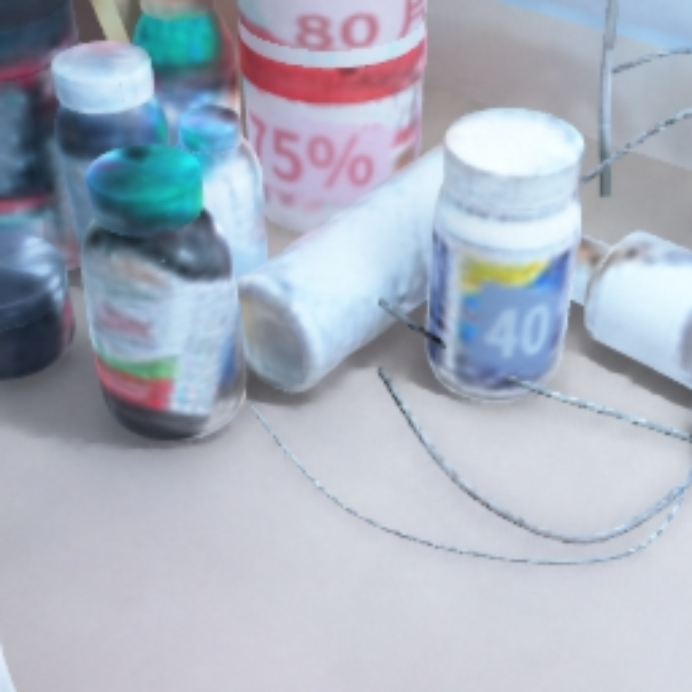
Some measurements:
Width-wise, the pill bottle @ (144, 336) comes in at 58 mm.
